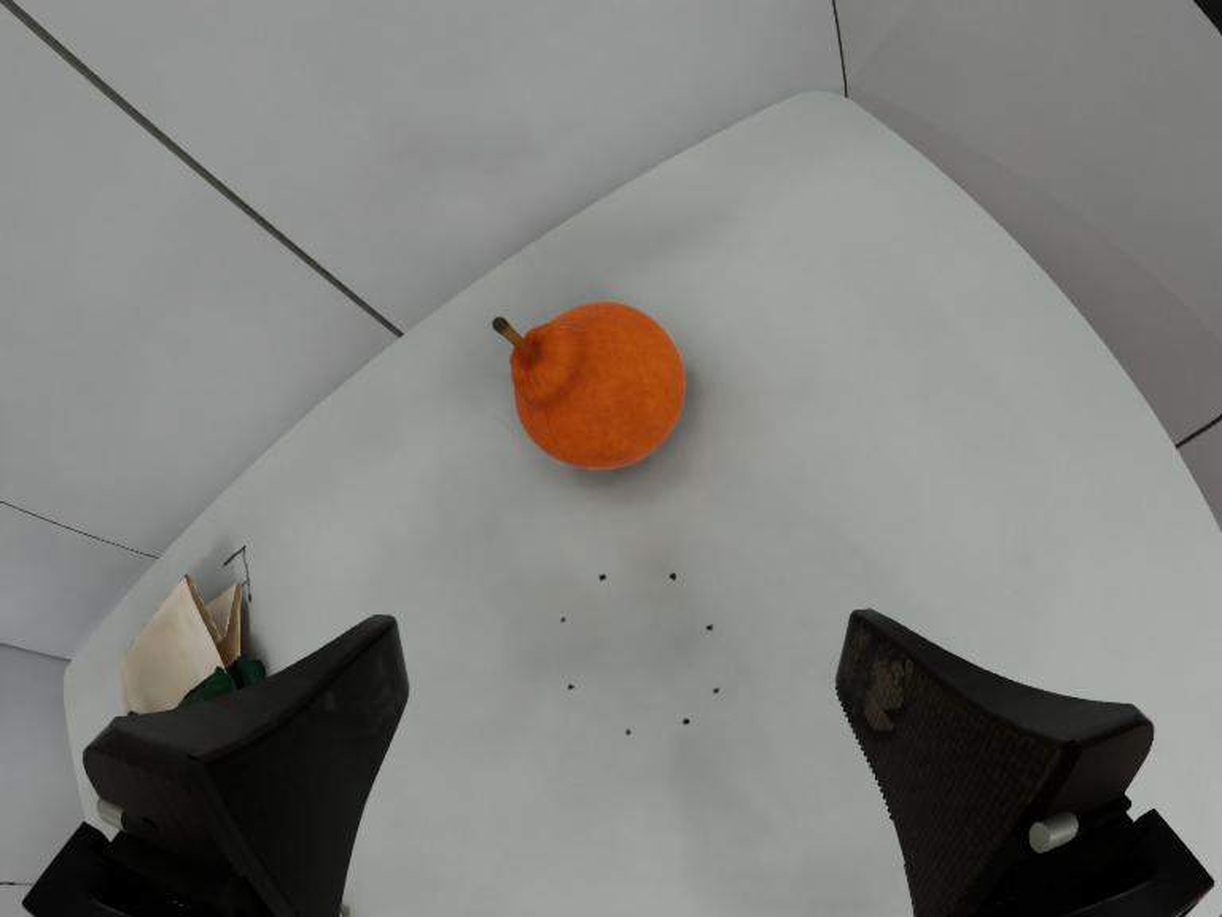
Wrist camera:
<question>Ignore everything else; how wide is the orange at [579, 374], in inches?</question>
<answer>3.2 in.</answer>
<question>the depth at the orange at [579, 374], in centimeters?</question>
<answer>22.8 cm.</answer>
